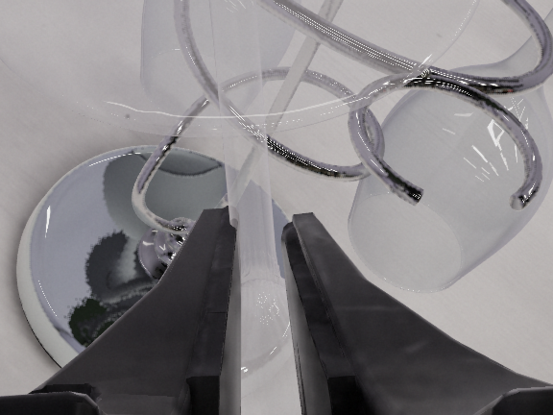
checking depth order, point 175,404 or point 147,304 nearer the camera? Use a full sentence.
Of point 147,304 and point 175,404, the one nearer the lens is point 175,404.

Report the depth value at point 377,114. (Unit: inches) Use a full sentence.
Point 377,114 appears at a camera distance of 21.8 inches.

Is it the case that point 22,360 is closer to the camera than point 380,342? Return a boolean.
false

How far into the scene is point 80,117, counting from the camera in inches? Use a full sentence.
Relative to the camera, point 80,117 sits at a depth of 18.8 inches.

